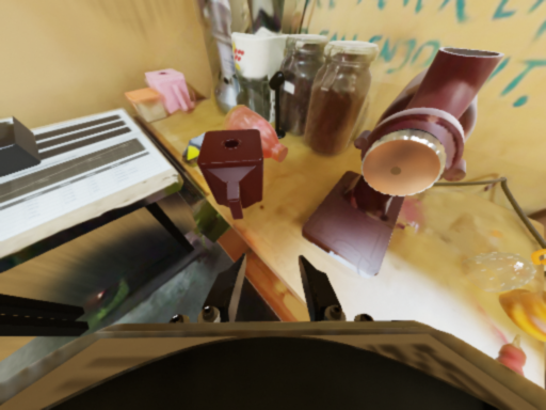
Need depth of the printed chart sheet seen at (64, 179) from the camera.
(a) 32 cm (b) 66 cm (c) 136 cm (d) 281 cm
a
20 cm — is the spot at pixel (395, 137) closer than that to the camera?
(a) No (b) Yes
b
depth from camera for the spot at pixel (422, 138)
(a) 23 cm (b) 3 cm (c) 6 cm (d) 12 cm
d
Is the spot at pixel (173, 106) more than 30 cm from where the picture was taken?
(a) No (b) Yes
b
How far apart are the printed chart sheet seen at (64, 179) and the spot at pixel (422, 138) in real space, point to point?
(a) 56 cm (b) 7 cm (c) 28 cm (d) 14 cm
a
